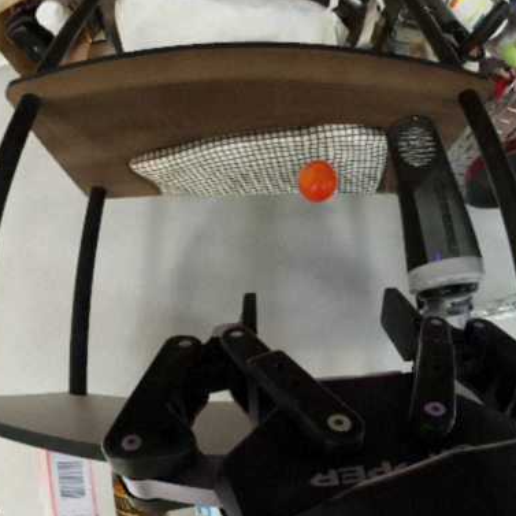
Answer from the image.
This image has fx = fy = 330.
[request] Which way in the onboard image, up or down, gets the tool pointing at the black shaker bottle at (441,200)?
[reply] up
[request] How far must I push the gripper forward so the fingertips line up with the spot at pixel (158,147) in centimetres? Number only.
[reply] 29.4
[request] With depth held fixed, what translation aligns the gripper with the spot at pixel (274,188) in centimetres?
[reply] left: 0.8, then up: 2.4
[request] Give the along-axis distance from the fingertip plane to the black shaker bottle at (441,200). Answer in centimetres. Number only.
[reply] 16.4
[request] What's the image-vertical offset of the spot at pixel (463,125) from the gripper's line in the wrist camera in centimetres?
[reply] up: 13.7
